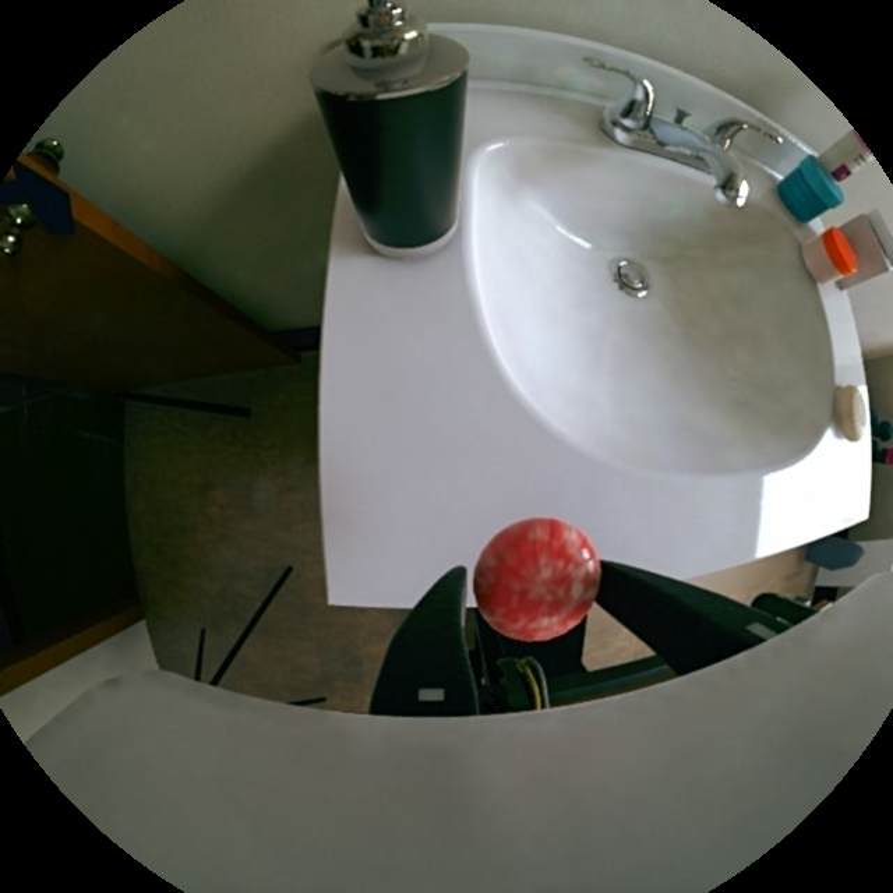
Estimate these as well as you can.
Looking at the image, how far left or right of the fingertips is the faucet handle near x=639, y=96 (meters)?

right 0.125

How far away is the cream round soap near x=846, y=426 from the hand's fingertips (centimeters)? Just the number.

38.4

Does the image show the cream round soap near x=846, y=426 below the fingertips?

no

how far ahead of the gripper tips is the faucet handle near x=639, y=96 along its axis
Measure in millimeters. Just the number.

20

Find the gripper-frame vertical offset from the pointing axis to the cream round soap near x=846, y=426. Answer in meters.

up 0.077

